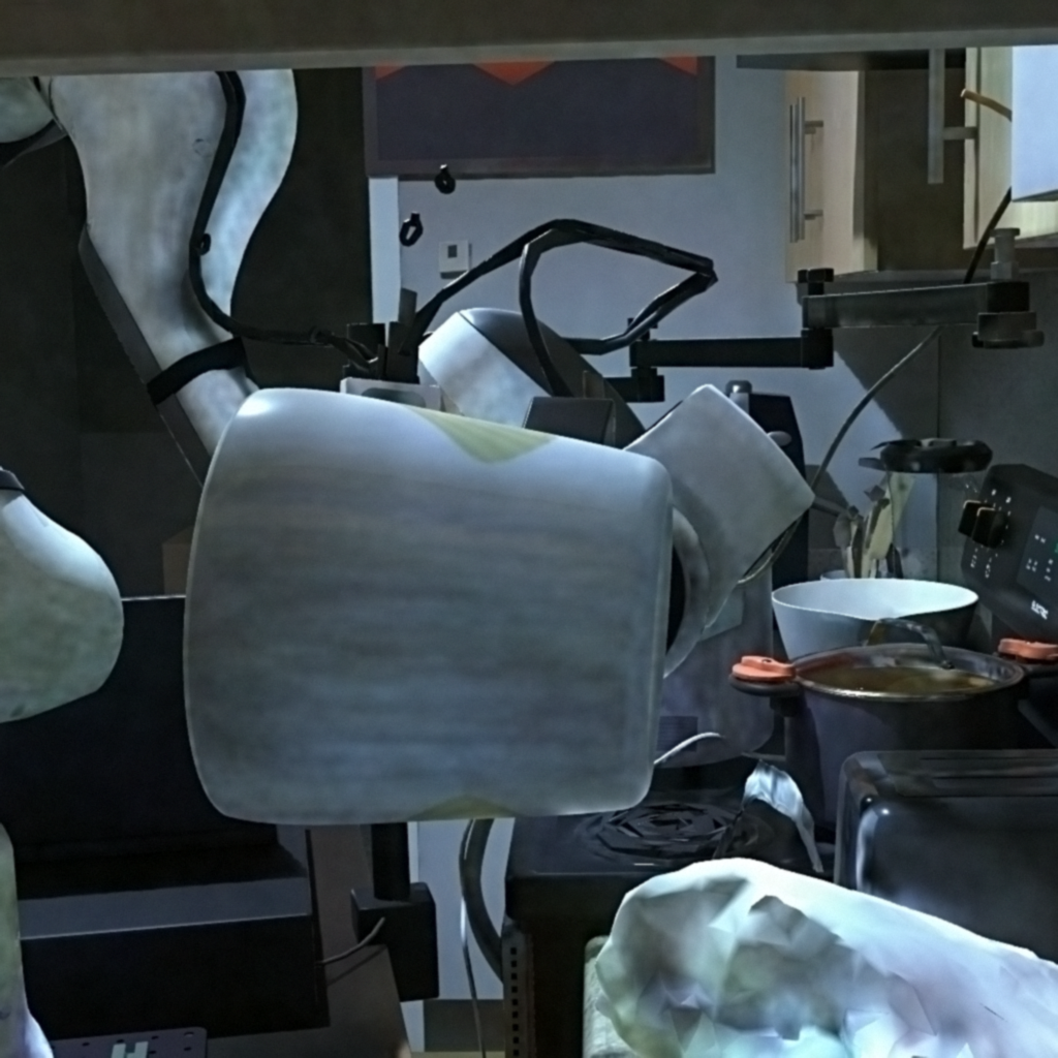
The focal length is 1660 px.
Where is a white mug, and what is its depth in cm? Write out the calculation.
Position in the image: (355, 628)
Edge pixels: (186, 598), (667, 635)
Size in pixels = √((667 − 186)² + (635 − 598)²) = 482 px
Physical size ≈ 10.5 cm
Distance = focal length × physical size ÷ size in pixels = 1660 × 10.5 ÷ 482 = 36.2 cm
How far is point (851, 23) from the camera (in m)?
0.253
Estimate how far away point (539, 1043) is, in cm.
147.1
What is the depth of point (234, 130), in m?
0.732
